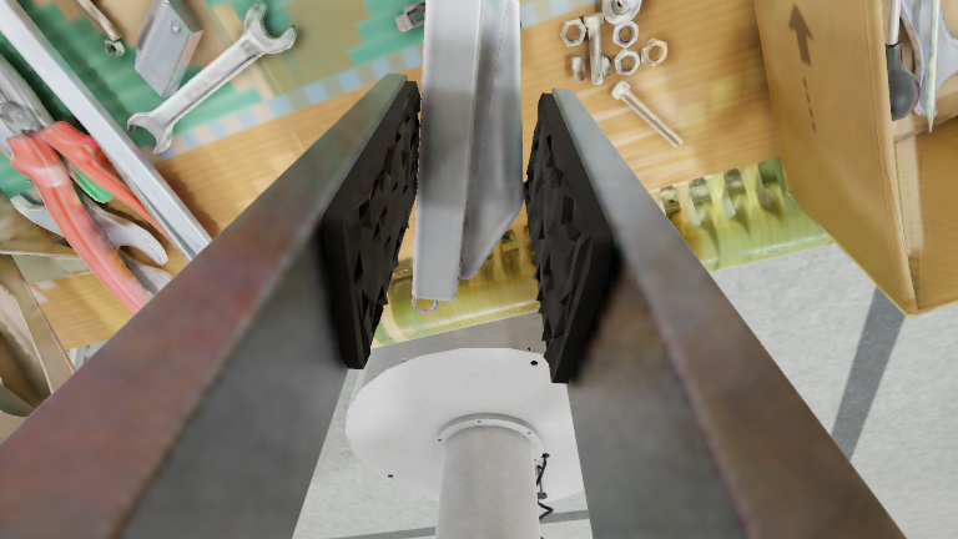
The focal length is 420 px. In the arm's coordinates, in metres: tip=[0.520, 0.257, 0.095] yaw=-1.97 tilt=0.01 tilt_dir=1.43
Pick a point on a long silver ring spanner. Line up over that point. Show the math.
Long silver ring spanner: pixel (101, 125)
Spot straight below the gripper: (485, 28)
Error right in the image: about -0.197 m
Error up in the image: about -0.059 m
Image right, in the arm's axes = (cos(yaw), sin(yaw)) = (cos(-1.97), sin(-1.97)) = (-0.389, -0.921)
Image up, in the arm's axes = (-sin(yaw), cos(yaw)) = (0.921, -0.389)
Move = error right * image right + error up * image up = -0.197 * (-0.389, -0.921) + (-0.059) * (0.921, -0.389) = (0.022, 0.204) m
Goal = tip + move = (0.520, 0.257) + (0.022, 0.204) = (0.542, 0.461) m
Length of the move = sqrt(0.022^2 + 0.204^2) = 0.205 m
Lined up before the move (within 0.02 m)? 0.205 >= 0.02, so no
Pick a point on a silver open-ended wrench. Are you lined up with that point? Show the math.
Silver open-ended wrench: pixel (212, 75)
Spot straight below the gripper: (485, 28)
Error right in the image: about -0.143 m
Error up in the image: about -0.034 m
Image right, in the arm's axes = (cos(yaw), sin(yaw)) = (cos(-1.97), sin(-1.97)) = (-0.389, -0.921)
Image up, in the arm's axes = (-sin(yaw), cos(yaw)) = (0.921, -0.389)
Move = error right * image right + error up * image up = -0.143 * (-0.389, -0.921) + (-0.034) * (0.921, -0.389) = (0.024, 0.145) m
Goal = tip + move = (0.520, 0.257) + (0.024, 0.145) = (0.544, 0.402) m
Length of the move = sqrt(0.024^2 + 0.145^2) = 0.147 m
Lined up (within 0.02 m)? 0.147 >= 0.02, so no
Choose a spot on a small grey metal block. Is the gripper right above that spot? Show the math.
Small grey metal block: pixel (159, 31)
Spot straight below the gripper: (485, 28)
Error right in the image: about -0.158 m
Error up in the image: about -0.014 m
Image right, in the arm's axes = (cos(yaw), sin(yaw)) = (cos(-1.97), sin(-1.97)) = (-0.389, -0.921)
Image up, in the arm's axes = (-sin(yaw), cos(yaw)) = (0.921, -0.389)
Move = error right * image right + error up * image up = -0.158 * (-0.389, -0.921) + (-0.014) * (0.921, -0.389) = (0.049, 0.151) m
Goal = tip + move = (0.520, 0.257) + (0.049, 0.151) = (0.569, 0.408) m
Length of the move = sqrt(0.049^2 + 0.151^2) = 0.159 m
Lined up (within 0.02 m)? 0.159 >= 0.02, so no
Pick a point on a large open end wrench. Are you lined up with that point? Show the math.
Large open end wrench: pixel (125, 235)
Spot straight below the gripper: (485, 28)
Error right in the image: about -0.226 m
Error up in the image: about -0.139 m
Image right, in the arm's axes = (cos(yaw), sin(yaw)) = (cos(-1.97), sin(-1.97)) = (-0.389, -0.921)
Image up, in the arm's axes = (-sin(yaw), cos(yaw)) = (0.921, -0.389)
Move = error right * image right + error up * image up = -0.226 * (-0.389, -0.921) + (-0.139) * (0.921, -0.389) = (-0.040, 0.262) m
Goal = tip + move = (0.520, 0.257) + (-0.040, 0.262) = (0.480, 0.519) m
Length of the move = sqrt((-0.040)^2 + 0.262^2) = 0.265 m
Lined up (within 0.02 m)? 0.265 >= 0.02, so no
